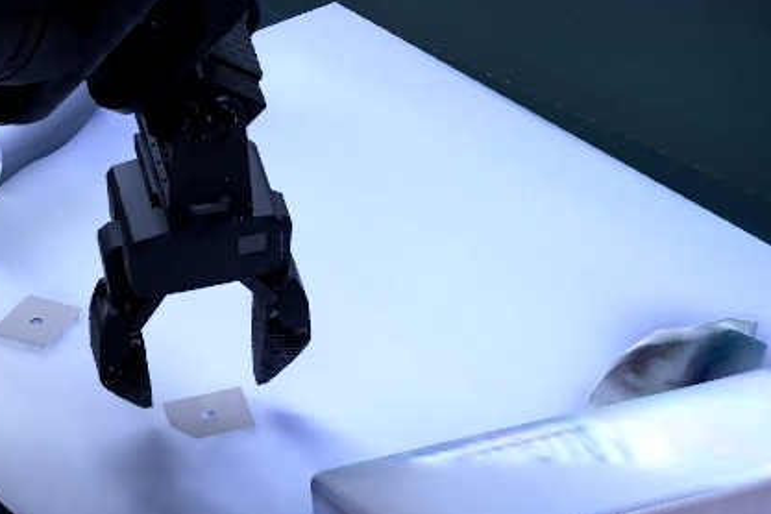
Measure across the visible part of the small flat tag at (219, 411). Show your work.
True size: about 4.4 cm
Endpoints: (169, 423), (247, 406)
Apparent size = sqrt((247 - 169)^2 + (423 - 406)^2) = 80 px
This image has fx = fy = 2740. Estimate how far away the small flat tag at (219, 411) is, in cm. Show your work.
Depth = focal length * true size / apparent size = 2740 * 4.4 / 80 = 150.7 cm
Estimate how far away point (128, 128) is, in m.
1.79
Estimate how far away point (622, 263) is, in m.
1.64
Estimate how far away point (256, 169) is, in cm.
138.8
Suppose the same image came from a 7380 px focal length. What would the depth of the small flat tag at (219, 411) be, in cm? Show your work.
Depth = focal length * true size / apparent size = 7380 * 4.4 / 80 = 405.9 cm
